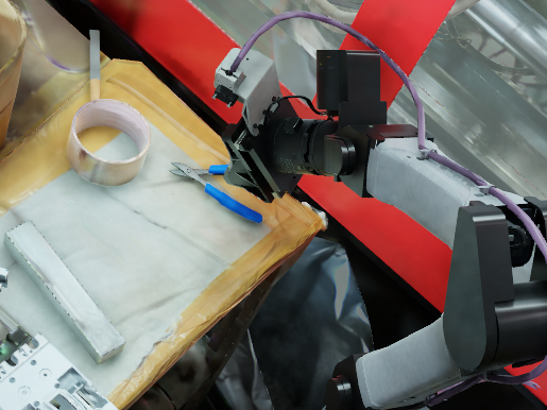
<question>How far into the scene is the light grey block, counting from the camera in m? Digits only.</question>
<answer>1.120</answer>
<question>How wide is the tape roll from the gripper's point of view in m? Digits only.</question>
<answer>0.086</answer>
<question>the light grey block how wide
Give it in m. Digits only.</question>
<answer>0.037</answer>
